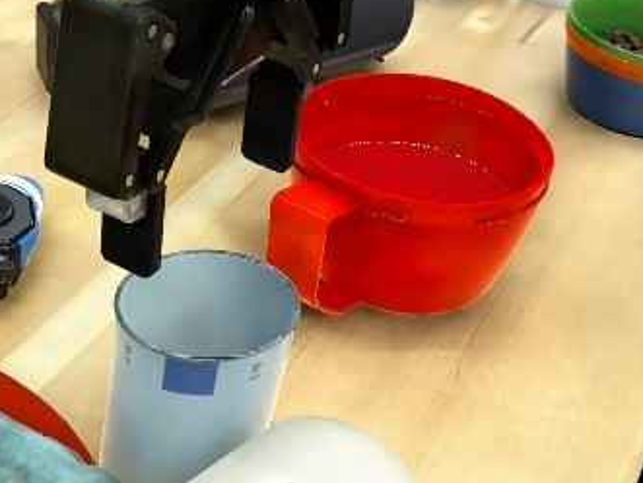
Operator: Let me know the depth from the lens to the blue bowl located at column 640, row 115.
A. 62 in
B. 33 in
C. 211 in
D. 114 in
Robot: B.
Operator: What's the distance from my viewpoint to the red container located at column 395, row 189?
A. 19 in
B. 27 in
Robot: B.
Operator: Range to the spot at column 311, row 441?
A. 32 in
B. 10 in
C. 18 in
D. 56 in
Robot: C.
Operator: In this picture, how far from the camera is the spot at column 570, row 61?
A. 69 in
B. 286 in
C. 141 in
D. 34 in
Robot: D.
